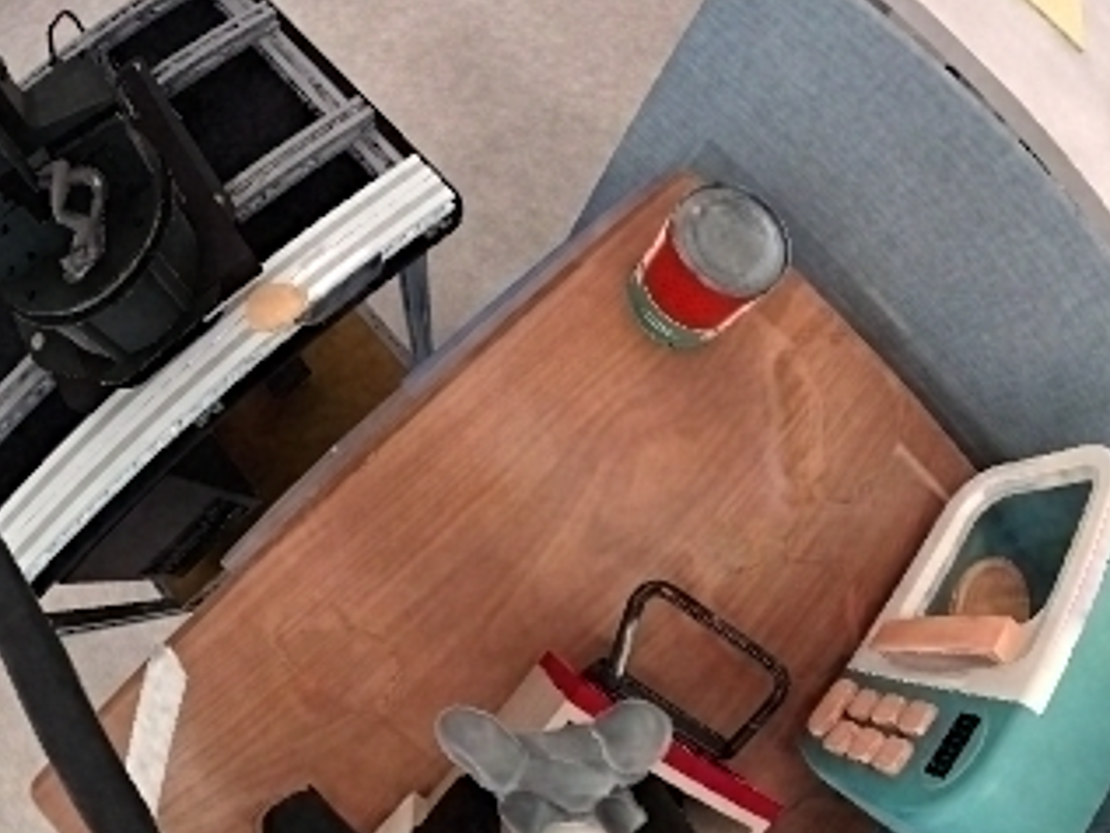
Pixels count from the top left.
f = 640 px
### How wide is the tall can at (684, 295), for grasping purposes?
5.9 cm

### Out of the gray plush toy at (551, 782) and the tall can at (684, 295), which is closer in?
The gray plush toy

### How long would the tall can at (684, 295) be if I held it up to a ruler?
9.8 cm

